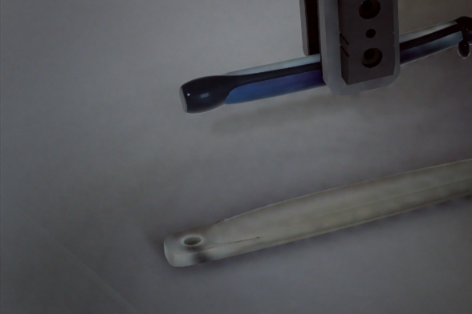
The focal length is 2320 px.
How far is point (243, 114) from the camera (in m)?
0.692
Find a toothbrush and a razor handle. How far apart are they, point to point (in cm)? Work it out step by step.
Toothbrush: pixel (411, 187), depth ≈ 63.7 cm
Razor handle: pixel (275, 74), depth ≈ 66.8 cm
Gap in the image plane ≈ 5.0 cm
Depth gap = 66.8 - 63.7 = 3.1 cm
Straight-line distance = √(gap in the image plane² + depth gap²) = √(5.0² + 3.1²) = 5.9 cm
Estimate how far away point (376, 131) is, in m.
0.679
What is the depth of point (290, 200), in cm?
63.3
